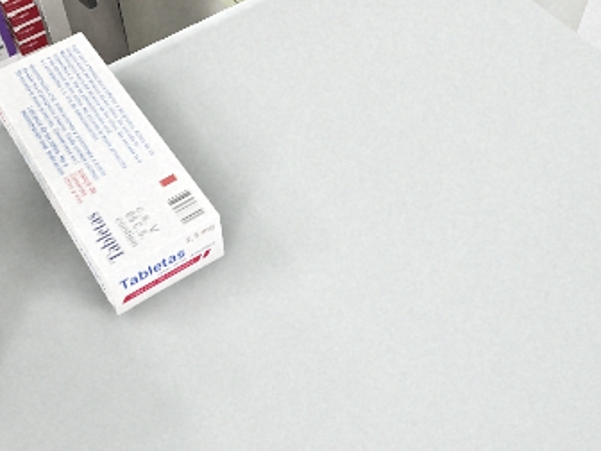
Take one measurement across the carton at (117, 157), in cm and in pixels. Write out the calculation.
True size ≈ 4.6 cm
Opposite edges: (48, 199), (157, 133)
Size in the image = sqrt((157 - 48)^2 + (199 - 133)^2) = 127 px
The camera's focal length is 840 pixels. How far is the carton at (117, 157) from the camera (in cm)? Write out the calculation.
Distance from the camera = focal length * true size / size in the image = 840 * 4.6 / 127 = 30.4 cm
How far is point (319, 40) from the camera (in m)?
0.362
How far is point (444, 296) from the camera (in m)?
0.281
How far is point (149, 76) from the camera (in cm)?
35.5
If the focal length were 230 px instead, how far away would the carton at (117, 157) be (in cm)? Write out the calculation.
Distance from the camera = focal length * true size / size in the image = 230 * 4.6 / 127 = 8.3 cm
